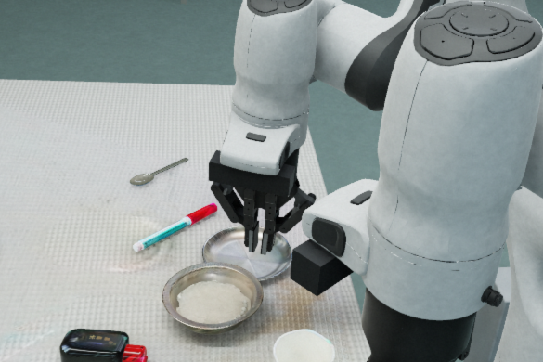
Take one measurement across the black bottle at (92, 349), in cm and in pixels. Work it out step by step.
Physical size ≈ 7.8 cm
Opposite edges: (59, 347), (124, 352)
Size in the image = √((124 - 59)² + (352 - 347)²) = 65 px
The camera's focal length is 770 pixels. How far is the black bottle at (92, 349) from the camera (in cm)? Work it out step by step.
Depth = focal length · physical size / size in the image = 770 · 7.8 / 65 = 92.4 cm
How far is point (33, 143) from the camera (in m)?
1.38
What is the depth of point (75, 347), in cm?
94.0
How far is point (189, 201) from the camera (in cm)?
129.2
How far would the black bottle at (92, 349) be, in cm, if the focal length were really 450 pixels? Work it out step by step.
Depth = focal length · physical size / size in the image = 450 · 7.8 / 65 = 54.0 cm
